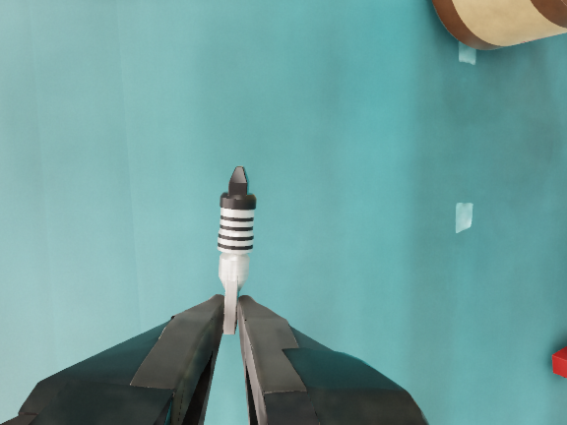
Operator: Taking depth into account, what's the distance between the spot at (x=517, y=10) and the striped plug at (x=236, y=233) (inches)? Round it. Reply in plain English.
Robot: approx 7 in
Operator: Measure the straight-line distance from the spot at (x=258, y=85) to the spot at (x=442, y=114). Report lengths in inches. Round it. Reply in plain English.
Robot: Roughly 4 in.
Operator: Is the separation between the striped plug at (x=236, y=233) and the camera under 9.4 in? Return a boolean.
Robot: True
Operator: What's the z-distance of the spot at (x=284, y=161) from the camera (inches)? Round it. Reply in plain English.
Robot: The depth is 9 in.
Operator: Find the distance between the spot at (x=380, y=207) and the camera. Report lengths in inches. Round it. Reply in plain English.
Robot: 10 in, roughly.
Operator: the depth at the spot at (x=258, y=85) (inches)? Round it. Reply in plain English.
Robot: Looks like 9 in.
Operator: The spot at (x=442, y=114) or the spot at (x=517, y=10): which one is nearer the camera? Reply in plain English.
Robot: The spot at (x=517, y=10) is closer.
